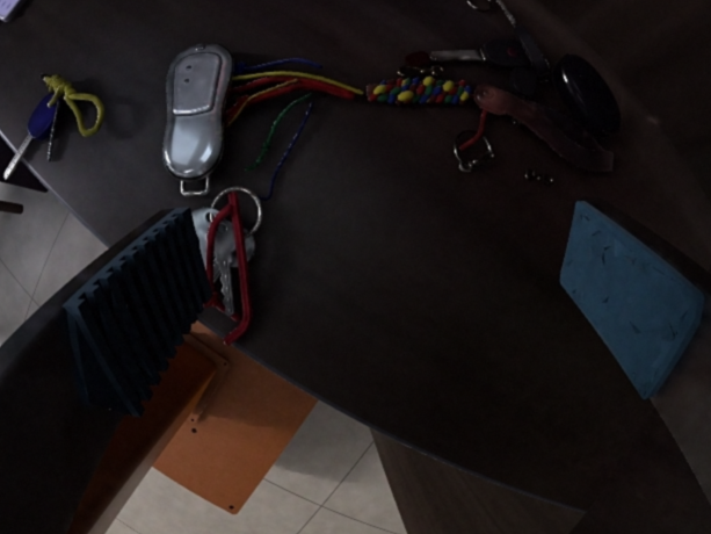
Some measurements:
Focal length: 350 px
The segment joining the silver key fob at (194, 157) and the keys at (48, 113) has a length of 14.0 cm.
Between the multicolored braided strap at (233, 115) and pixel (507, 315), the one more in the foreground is the multicolored braided strap at (233, 115).
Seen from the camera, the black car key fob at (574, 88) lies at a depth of 19.5 cm.
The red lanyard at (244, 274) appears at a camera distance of 18.5 cm.
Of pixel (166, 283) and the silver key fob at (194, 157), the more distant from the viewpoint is the silver key fob at (194, 157).
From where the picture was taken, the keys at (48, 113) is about 16.6 cm away.
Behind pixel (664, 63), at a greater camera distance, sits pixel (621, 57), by 3.0 cm.
